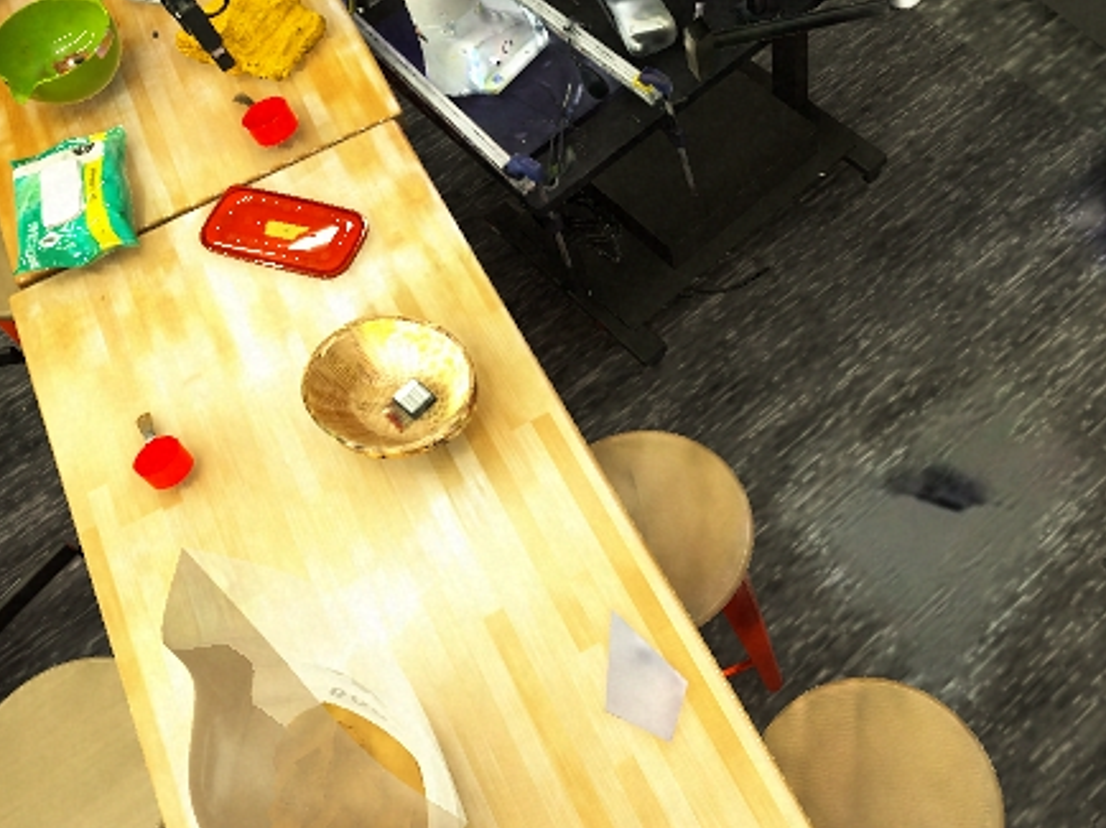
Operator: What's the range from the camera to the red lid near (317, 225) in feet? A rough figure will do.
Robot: 5 feet
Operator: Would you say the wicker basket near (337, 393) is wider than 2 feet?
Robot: No
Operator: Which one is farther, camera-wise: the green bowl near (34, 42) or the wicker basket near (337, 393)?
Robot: The green bowl
